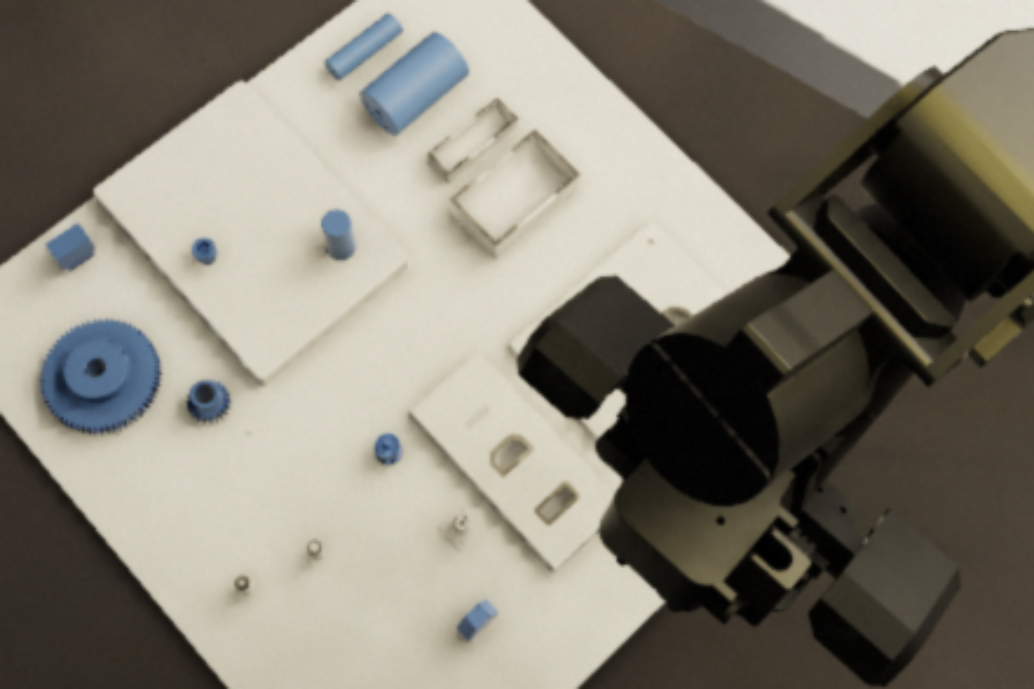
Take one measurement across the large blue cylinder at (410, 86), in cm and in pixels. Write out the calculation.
Actual span ≈ 6.4 cm
Edges: (373, 117), (457, 48)
Span in the image = √((457 − 373)² + (117 − 48)²) = 109 px
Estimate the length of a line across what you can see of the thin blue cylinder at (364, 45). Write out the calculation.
Actual span ≈ 5.2 cm
Edges: (329, 72), (398, 20)
Span in the image = √((398 − 329)² + (72 − 20)²) = 86 px
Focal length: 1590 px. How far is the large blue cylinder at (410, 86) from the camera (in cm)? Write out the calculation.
Depth = focal length × actual span ÷ span in the image = 1590 × 6.4 ÷ 109 = 93.4 cm
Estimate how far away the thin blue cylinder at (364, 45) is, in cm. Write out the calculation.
Depth = focal length × actual span ÷ span in the image = 1590 × 5.2 ÷ 86 = 96.1 cm
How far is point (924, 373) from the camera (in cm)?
49.8
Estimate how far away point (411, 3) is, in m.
0.970
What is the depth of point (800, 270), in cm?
51.6
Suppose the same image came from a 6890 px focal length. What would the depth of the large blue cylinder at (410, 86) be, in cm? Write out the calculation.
Depth = focal length × actual span ÷ span in the image = 6890 × 6.4 ÷ 109 = 404.6 cm
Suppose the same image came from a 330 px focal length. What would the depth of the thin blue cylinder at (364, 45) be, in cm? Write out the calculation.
Depth = focal length × actual span ÷ span in the image = 330 × 5.2 ÷ 86 = 20.0 cm
